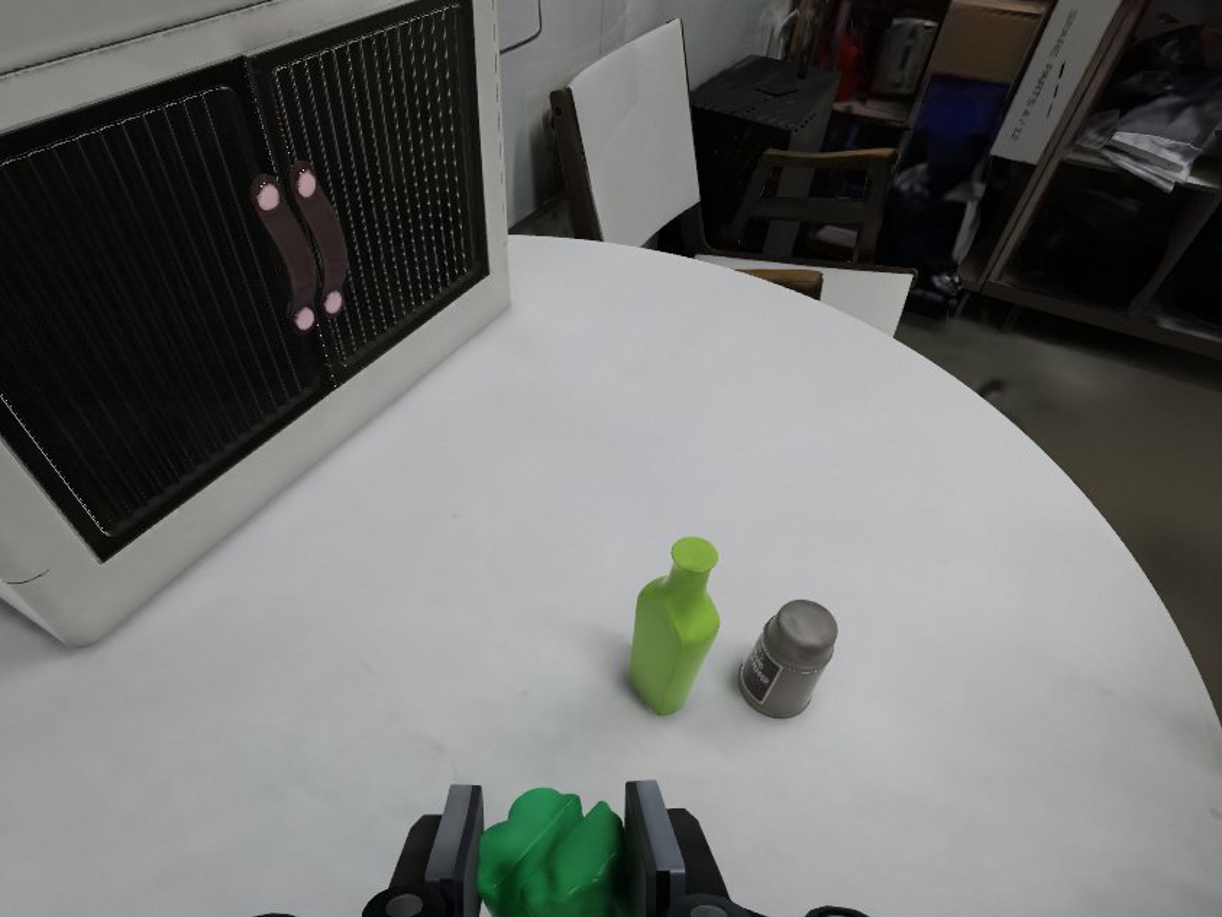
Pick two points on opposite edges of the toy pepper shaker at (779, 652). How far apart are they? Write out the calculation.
Physical size ≈ 3.8 cm
Endpoints: (756, 641), (822, 674)
Apparent size = √((822 - 756)² + (674 - 641)²) = 74 px
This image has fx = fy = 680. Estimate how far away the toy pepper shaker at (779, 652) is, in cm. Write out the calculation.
Depth = focal length · physical size / apparent size = 680 · 3.8 / 74 = 34.9 cm
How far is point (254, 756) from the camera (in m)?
0.371
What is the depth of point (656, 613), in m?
0.340
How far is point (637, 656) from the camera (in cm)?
38.2
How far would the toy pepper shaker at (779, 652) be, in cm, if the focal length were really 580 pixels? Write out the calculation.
Depth = focal length · physical size / apparent size = 580 · 3.8 / 74 = 29.8 cm
